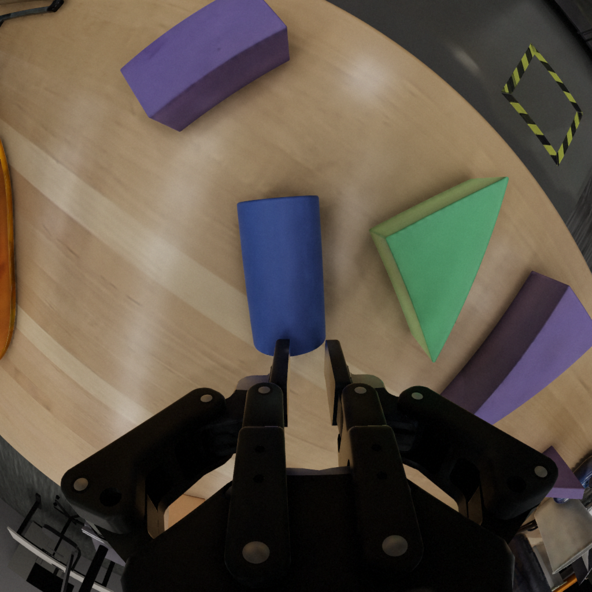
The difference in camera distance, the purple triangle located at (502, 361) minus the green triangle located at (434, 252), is 30 mm.
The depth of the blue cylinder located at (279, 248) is 125 mm.
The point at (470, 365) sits 182 mm from the camera.
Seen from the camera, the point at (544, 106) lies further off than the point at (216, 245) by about 749 mm.
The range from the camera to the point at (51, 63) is 119 mm.
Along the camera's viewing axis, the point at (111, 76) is 129 mm out.
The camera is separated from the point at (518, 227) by 156 mm.
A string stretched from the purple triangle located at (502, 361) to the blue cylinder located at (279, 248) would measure 155 mm.
